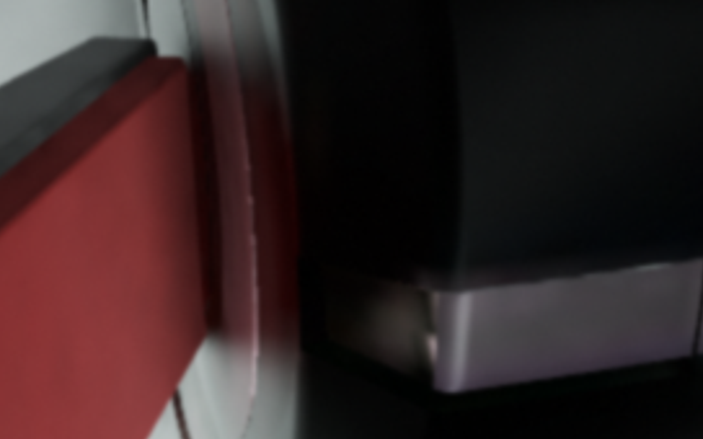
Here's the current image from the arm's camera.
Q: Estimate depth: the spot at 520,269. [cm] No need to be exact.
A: 7 cm.
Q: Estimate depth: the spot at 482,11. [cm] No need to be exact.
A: 7 cm.
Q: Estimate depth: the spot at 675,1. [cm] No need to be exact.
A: 7 cm.
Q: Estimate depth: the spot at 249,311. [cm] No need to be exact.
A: 9 cm.
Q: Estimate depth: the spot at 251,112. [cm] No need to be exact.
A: 9 cm.
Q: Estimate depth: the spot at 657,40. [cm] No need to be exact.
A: 7 cm.
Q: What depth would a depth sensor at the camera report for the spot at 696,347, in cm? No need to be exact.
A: 8 cm.
